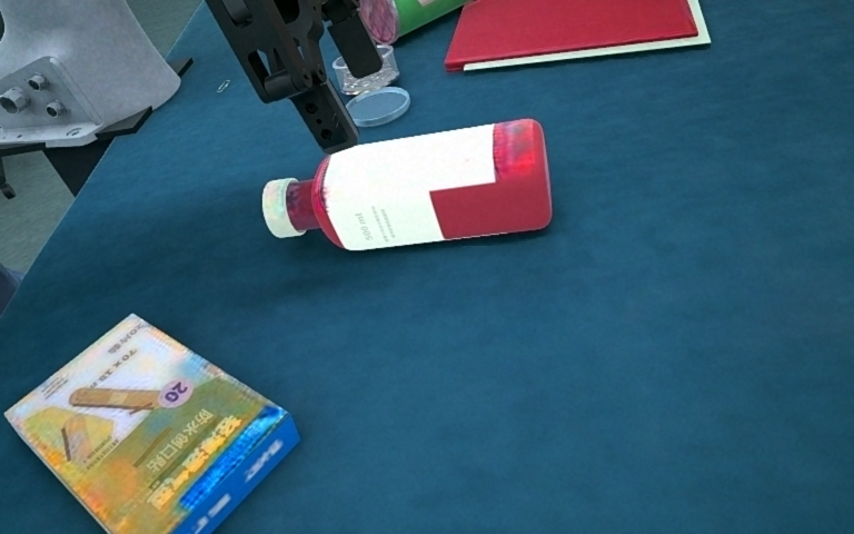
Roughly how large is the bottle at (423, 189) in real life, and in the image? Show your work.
Real span ≈ 17.3 cm
Opposite edges: (286, 209), (548, 171)
Span in the image = sqrt((548 - 286)^2 + (209 - 171)^2) = 265 px
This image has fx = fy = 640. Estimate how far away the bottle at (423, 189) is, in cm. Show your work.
Depth = focal length * real span / span in the image = 640 * 17.3 / 265 = 41.8 cm
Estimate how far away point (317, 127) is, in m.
0.332
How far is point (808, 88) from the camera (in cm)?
46.5
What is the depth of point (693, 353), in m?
0.316
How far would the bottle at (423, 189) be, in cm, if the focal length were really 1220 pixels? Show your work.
Depth = focal length * real span / span in the image = 1220 * 17.3 / 265 = 79.6 cm
